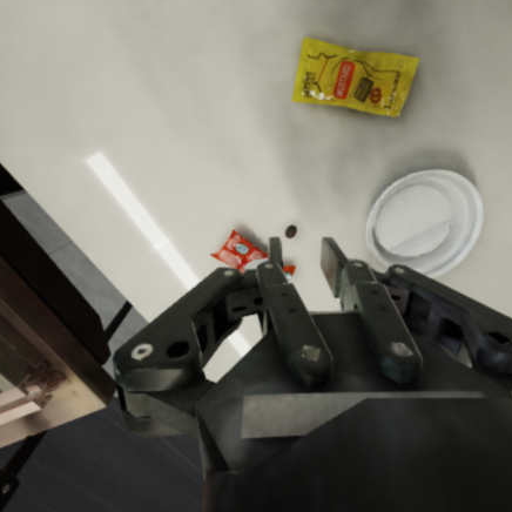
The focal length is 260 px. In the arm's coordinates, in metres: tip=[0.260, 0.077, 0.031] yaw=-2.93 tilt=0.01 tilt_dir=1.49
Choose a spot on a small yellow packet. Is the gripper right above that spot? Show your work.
Small yellow packet: pixel (364, 81)
Spot straight below the gripper: (291, 227)
Gap right in the picture ≈ 0.045 m
Gap up in the picture ≈ 0.106 m
Picture right, in the arm's axes = (cos(yaw), sin(yaw)) = (cos(-2.93), sin(-2.93)) = (-0.978, -0.210)
Picture up, in the arm's axes = (-sin(yaw), cos(yaw)) = (0.210, -0.978)
Move = gap right · picture right + gap up · picture up = 0.045 · (-0.978, -0.210) + 0.106 · (0.210, -0.978) = (-0.022, -0.113) m
Goal = tip + move = (0.260, 0.077) + (-0.022, -0.113) = (0.238, -0.036) m
Distance to move = √((-0.022)² + (-0.113)²) = 0.115 m
Lined up (within 0.02 m)? 0.115 ≥ 0.02, so no
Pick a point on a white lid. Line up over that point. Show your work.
White lid: pixel (408, 223)
Spot straight below the gripper: (291, 227)
Gap right in the picture ≈ 0.099 m
Gap up in the picture ≈ 0.002 m
Picture right, in the arm's axes = (cos(yaw), sin(yaw)) = (cos(-2.93), sin(-2.93)) = (-0.978, -0.210)
Picture up, in the arm's axes = (-sin(yaw), cos(yaw)) = (0.210, -0.978)
Move = gap right · picture right + gap up · picture up = 0.099 · (-0.978, -0.210) + 0.002 · (0.210, -0.978) = (-0.096, -0.023) m
Goal = tip + move = (0.260, 0.077) + (-0.096, -0.023) = (0.164, 0.054) m
Distance to move = √((-0.096)² + (-0.023)²) = 0.099 m
Lined up already (within 0.02 m)? 0.099 ≥ 0.02, so no
